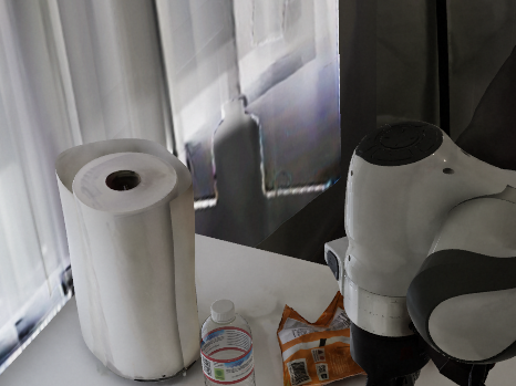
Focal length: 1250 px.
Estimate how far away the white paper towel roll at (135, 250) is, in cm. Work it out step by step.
Real size ≈ 31.3 cm
Endpoints: (118, 139), (156, 379)
Size in the image = √((156 − 118)² + (379 − 139)²) = 243 px
Depth = focal length × real size / size in the image = 1250 × 31.3 / 243 = 161.0 cm
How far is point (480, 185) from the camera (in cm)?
99.0
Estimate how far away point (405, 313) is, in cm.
106.7
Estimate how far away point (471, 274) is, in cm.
92.1
